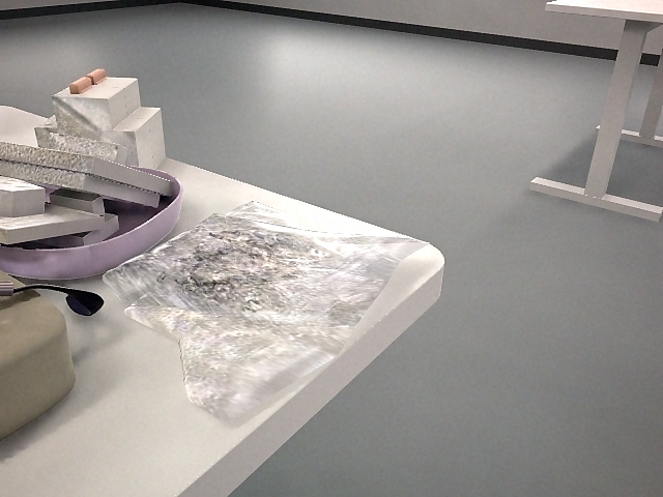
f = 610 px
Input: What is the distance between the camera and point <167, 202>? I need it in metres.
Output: 0.474 m
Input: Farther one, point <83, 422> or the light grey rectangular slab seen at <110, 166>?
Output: the light grey rectangular slab seen at <110, 166>
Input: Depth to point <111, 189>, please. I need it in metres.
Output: 0.411 m
